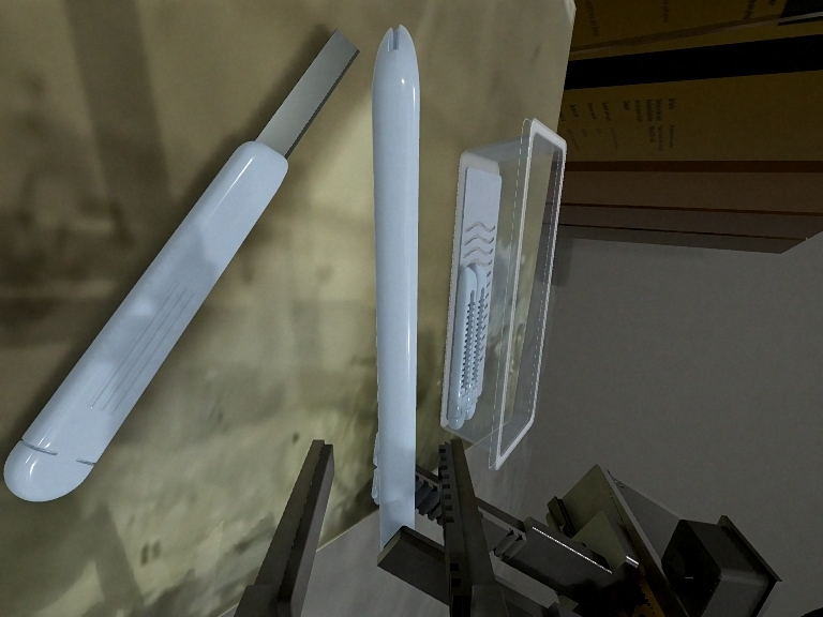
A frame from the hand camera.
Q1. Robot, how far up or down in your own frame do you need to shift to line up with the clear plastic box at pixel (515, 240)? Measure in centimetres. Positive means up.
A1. +2.9

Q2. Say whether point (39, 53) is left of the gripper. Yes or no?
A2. Yes

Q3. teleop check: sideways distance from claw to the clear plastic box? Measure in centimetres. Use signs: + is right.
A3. +8.9

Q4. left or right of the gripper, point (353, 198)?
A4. left

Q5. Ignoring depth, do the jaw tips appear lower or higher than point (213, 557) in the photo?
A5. Higher

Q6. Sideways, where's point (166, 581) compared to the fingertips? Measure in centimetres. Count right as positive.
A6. -9.9

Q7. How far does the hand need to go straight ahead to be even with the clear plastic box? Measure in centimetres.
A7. 22.8

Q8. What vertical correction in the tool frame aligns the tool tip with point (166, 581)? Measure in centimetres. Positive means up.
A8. -8.4

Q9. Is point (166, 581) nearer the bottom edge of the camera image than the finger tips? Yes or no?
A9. Yes

